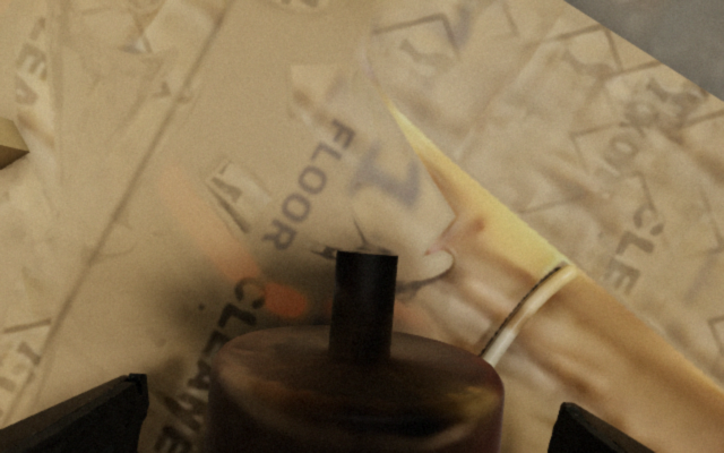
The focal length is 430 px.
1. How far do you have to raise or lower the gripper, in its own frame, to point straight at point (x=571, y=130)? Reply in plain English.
For the arm to point straight at point (x=571, y=130), its up/down shift in the tool frame is 0.052 m up.
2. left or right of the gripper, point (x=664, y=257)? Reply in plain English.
Right!
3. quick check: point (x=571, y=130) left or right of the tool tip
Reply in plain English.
Right, as far as I can tell.
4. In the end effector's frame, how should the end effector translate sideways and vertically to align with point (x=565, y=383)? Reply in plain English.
Move the gripper 0.063 m right and 0.018 m down.
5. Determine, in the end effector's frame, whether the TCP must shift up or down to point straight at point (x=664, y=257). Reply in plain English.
In the gripper's frame, the vertical direction toward point (x=664, y=257) is up.
